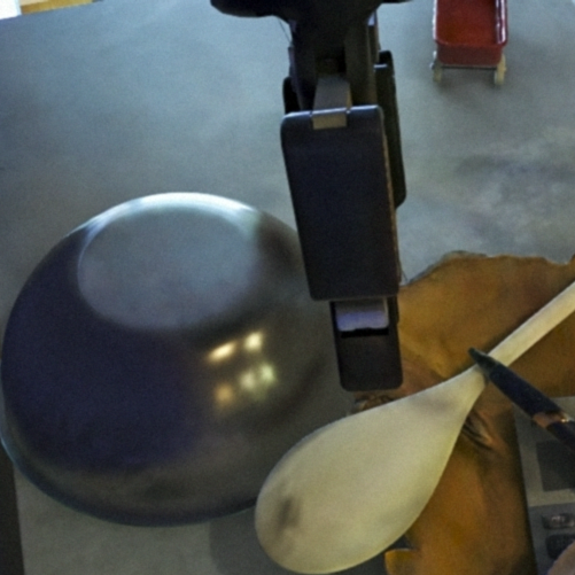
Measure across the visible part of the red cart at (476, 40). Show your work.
Actual span ≈ 4.8 cm
Edges: (433, 39), (507, 42)
Span in the image = √((507 − 433)² + (42 − 39)²) = 74 px
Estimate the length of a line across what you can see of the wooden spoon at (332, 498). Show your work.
Actual span ≈ 9.5 cm
Edges: (255, 538), (456, 437)
Span in the image = √((456 − 255)² + (538 − 437)²) = 225 px
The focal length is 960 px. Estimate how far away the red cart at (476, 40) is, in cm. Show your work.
Distance from the camera = focal length × actual span ÷ span in the image = 960 × 4.8 ÷ 74 = 62.3 cm
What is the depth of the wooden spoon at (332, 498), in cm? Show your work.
Distance from the camera = focal length × actual span ÷ span in the image = 960 × 9.5 ÷ 225 = 40.5 cm
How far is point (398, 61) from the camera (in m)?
0.692
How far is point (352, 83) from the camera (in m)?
0.271
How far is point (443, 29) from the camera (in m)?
0.673
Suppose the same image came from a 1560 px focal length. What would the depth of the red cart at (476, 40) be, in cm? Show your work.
Distance from the camera = focal length × actual span ÷ span in the image = 1560 × 4.8 ÷ 74 = 101.2 cm
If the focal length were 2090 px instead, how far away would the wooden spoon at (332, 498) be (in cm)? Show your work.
Distance from the camera = focal length × actual span ÷ span in the image = 2090 × 9.5 ÷ 225 = 88.2 cm
